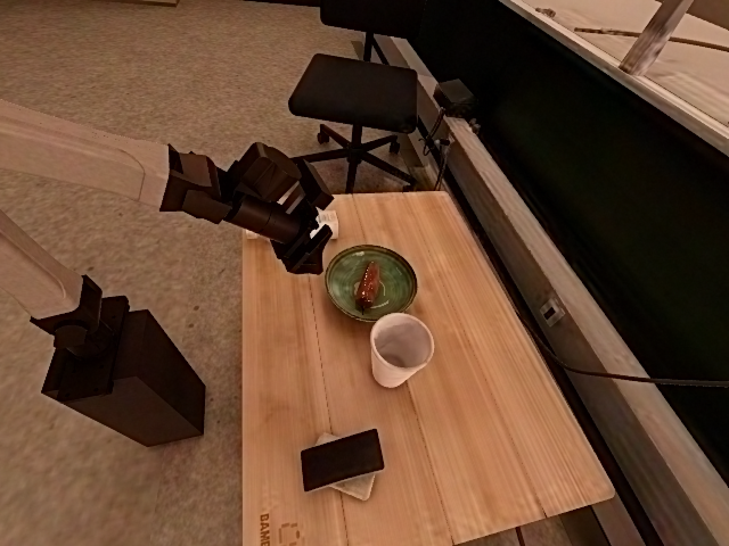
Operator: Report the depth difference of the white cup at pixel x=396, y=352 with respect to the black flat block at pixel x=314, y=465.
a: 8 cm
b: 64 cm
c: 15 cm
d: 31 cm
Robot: c: 15 cm
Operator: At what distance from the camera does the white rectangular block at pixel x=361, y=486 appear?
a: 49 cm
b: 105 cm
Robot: a: 49 cm
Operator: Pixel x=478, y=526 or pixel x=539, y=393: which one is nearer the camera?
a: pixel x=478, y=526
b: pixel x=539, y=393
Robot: a: pixel x=478, y=526
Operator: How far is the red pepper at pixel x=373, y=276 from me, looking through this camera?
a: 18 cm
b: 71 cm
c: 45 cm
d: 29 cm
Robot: b: 71 cm
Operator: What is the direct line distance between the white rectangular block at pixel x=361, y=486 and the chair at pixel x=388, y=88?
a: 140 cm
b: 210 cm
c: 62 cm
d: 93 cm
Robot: a: 140 cm
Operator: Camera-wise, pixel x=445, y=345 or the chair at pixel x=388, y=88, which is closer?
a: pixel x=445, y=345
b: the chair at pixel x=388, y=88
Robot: a: pixel x=445, y=345
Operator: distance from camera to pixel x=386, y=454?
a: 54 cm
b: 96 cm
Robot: a: 54 cm
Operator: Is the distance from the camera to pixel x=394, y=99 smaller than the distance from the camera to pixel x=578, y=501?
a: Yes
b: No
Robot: b: No
